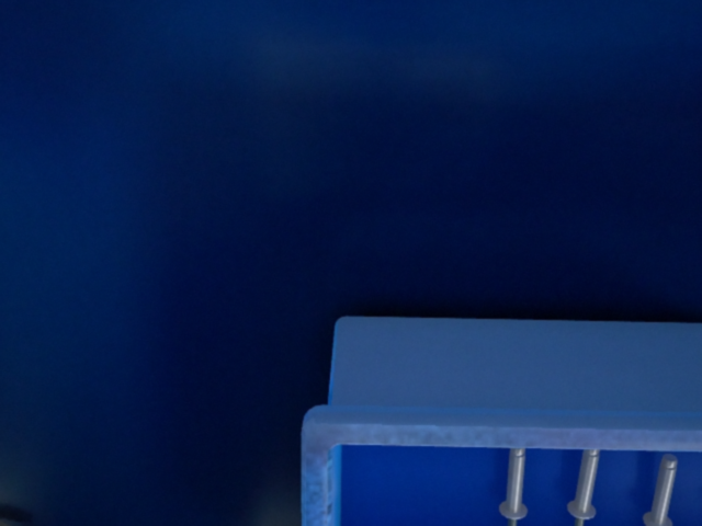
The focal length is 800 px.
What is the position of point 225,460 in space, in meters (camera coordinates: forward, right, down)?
(0.180, -0.028, 0.045)

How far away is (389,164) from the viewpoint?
0.16 meters

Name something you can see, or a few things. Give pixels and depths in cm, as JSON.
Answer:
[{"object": "silver rivet", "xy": [585, 487], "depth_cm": 17.2}]

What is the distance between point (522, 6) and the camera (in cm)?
15.0

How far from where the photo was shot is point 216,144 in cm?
15.8

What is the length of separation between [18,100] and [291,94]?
5.4 cm

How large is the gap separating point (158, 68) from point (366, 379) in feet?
0.24

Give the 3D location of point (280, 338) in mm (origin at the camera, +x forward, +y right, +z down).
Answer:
(171, -15, 16)

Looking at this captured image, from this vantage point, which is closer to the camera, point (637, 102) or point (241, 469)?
point (637, 102)

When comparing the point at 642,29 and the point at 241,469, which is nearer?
the point at 642,29

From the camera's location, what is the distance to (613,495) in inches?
7.05

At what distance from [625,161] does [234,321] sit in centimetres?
8.7

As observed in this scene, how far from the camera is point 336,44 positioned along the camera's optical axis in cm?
15.2

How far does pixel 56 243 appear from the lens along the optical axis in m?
0.17

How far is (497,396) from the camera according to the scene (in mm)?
134

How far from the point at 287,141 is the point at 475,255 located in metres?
0.04

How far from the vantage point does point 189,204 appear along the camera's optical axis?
0.16 m

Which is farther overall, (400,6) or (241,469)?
(241,469)
